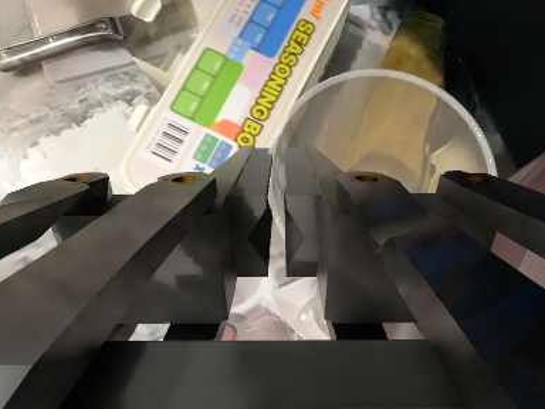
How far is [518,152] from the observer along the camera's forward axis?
26.9 centimetres

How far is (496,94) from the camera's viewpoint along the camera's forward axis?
0.885ft

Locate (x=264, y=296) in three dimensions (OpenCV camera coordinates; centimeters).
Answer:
(-0.6, 8.7, 25.2)

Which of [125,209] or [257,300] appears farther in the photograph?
[257,300]

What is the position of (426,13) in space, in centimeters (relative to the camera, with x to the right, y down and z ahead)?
(17.6, -21.6, 29.2)

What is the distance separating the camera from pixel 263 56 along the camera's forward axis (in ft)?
0.619

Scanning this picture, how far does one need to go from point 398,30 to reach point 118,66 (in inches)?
11.89

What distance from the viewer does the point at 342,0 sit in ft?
0.646

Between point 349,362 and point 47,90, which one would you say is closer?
point 349,362

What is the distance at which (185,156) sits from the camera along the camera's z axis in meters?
0.177

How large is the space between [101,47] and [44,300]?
13.52 inches

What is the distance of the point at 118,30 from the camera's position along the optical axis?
10.59 inches

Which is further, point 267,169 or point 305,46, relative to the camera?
point 305,46

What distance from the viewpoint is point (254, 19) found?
0.193m

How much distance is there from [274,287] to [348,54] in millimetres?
262

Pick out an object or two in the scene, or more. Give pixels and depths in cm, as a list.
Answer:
- kitchen knife (30, 56): 26.2 cm

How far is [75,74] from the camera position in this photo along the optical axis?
0.272 m

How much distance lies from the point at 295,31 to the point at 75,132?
0.232 metres
